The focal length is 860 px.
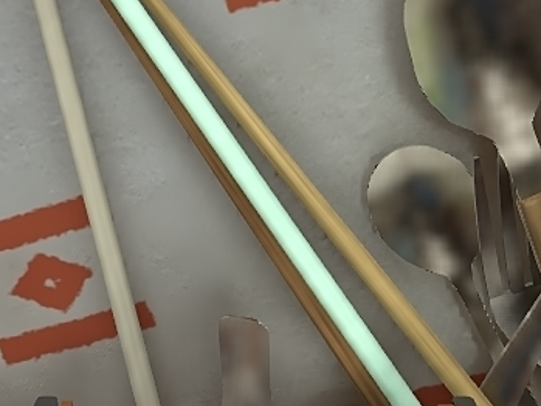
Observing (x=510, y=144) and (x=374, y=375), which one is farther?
(x=374, y=375)

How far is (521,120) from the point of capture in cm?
18.5

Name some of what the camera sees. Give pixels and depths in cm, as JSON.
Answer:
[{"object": "steel spoon", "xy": [458, 59], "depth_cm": 18.3}, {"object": "tan decorated chopstick", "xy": [279, 158], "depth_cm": 19.3}, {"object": "brown wooden chopstick", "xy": [371, 399], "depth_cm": 21.6}, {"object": "small steel teaspoon", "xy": [437, 223], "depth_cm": 21.0}]

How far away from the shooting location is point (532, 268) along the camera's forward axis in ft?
0.703

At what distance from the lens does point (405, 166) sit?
0.199m

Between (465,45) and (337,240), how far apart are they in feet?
0.171

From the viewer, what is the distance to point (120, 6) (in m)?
0.180

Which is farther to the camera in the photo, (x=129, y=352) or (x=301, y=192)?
(x=129, y=352)

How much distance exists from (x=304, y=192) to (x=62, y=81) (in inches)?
2.34

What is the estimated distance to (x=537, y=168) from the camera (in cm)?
18.6

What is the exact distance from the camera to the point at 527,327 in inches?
8.22

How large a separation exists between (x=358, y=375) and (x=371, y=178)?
0.051 metres

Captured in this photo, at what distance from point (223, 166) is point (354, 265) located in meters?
0.038

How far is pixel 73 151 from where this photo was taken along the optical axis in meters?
0.195

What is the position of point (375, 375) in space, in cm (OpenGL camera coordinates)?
(2.6, -4.3, -21.3)

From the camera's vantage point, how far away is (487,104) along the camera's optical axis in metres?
0.185

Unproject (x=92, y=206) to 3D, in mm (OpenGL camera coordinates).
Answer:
(-42, -1, -200)

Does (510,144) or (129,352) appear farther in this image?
(129,352)
